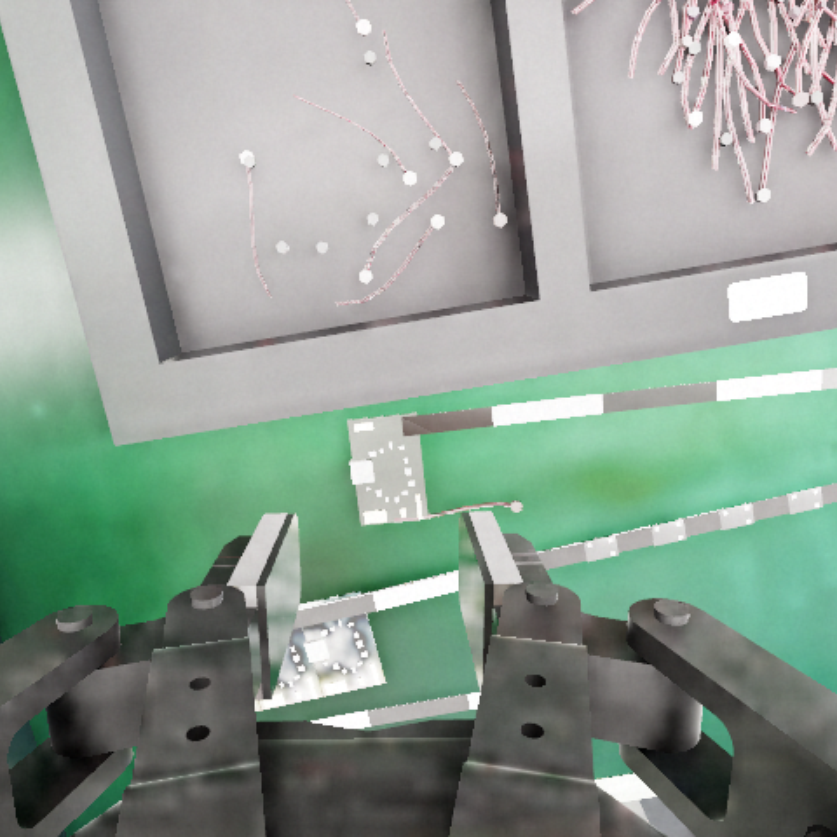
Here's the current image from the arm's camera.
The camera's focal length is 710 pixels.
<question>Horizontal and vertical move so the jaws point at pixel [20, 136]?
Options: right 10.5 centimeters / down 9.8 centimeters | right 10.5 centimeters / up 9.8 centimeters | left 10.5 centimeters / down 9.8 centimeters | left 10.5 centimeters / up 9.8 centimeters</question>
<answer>left 10.5 centimeters / up 9.8 centimeters</answer>
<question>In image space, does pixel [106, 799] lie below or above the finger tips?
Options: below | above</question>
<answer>below</answer>
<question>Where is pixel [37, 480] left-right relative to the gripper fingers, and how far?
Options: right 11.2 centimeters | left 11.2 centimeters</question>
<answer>left 11.2 centimeters</answer>
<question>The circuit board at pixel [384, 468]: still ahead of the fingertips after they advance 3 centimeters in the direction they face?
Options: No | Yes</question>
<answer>Yes</answer>
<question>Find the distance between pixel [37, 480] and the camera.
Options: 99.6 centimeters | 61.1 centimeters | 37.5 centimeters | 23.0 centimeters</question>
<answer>23.0 centimeters</answer>
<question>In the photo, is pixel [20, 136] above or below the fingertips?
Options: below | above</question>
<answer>above</answer>
